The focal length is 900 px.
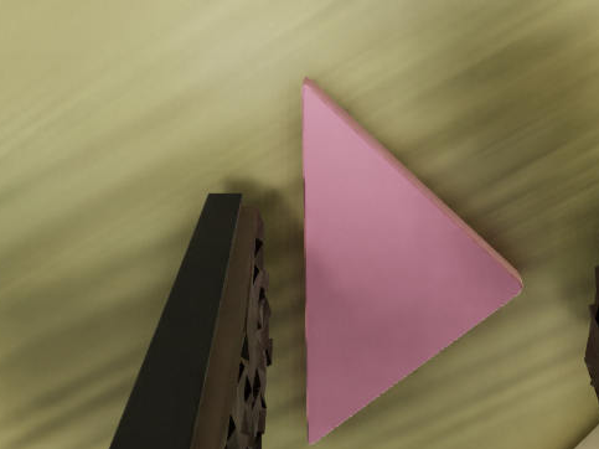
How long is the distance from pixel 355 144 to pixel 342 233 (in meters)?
0.013

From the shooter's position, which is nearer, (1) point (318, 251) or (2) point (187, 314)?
(2) point (187, 314)

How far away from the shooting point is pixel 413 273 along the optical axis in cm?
11.8

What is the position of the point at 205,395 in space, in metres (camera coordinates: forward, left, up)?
(0.080, 0.008, -0.015)

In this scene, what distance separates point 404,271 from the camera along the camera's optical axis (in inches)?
4.63

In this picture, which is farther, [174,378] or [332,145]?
[332,145]

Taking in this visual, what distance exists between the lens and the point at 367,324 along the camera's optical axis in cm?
12.2

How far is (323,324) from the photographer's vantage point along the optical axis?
0.403 feet

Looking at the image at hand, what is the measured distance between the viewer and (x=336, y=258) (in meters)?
0.117

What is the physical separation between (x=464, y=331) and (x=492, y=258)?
1.2 centimetres

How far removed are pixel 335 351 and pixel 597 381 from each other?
35 millimetres

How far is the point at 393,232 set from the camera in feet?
0.376

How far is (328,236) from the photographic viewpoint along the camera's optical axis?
115mm

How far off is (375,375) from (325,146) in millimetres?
37

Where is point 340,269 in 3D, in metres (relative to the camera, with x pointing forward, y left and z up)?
(0.118, -0.005, -0.006)

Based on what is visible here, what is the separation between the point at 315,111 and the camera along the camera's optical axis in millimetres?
106

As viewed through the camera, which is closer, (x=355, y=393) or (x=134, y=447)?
(x=134, y=447)
